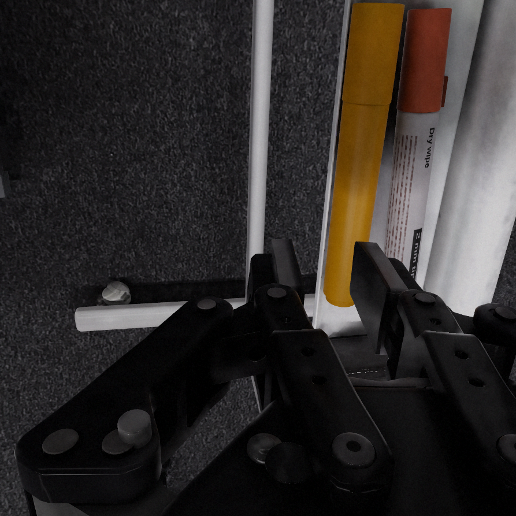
Is it a move to the right to line the TCP up with the white marker seen at 405,242? Answer: yes
Is it a move to the right to line the TCP up with the yellow-orange marker seen at 357,186? Answer: yes
Is it a move to the right to line the TCP up with pixel 452,10? Answer: yes
